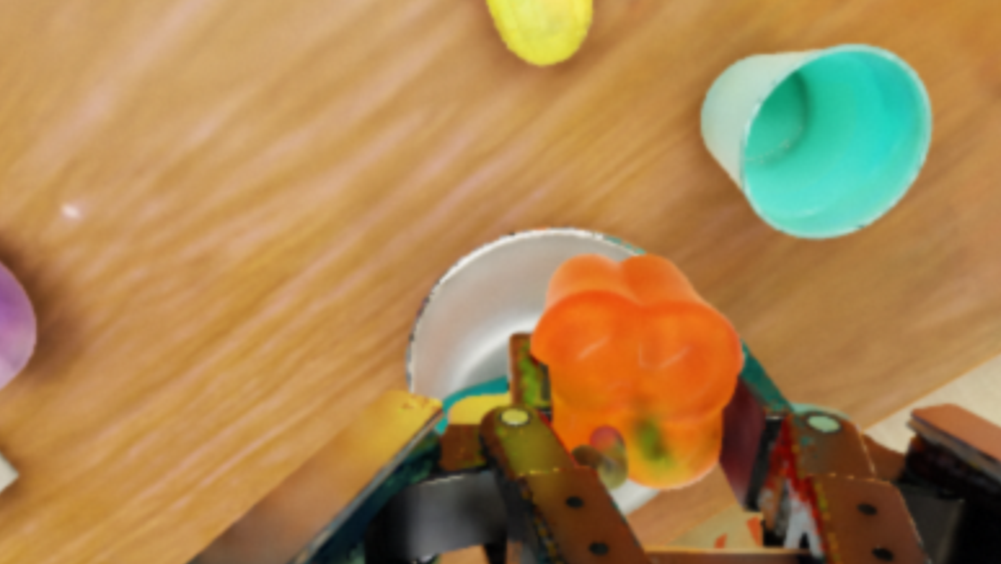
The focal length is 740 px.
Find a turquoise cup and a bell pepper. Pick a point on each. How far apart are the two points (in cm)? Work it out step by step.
Turquoise cup: at (849, 128), depth ≈ 23.1 cm
Bell pepper: at (681, 355), depth ≈ 14.1 cm
Offset across the image ≈ 10.5 cm
Depth offset = 23.1 - 14.1 = 9.0 cm
Straight-line distance = √(offset across the image² + depth offset²) = √(10.5² + 9.0²) = 13.8 cm
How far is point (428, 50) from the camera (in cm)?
24.9
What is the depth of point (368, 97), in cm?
25.6
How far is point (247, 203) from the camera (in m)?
0.27
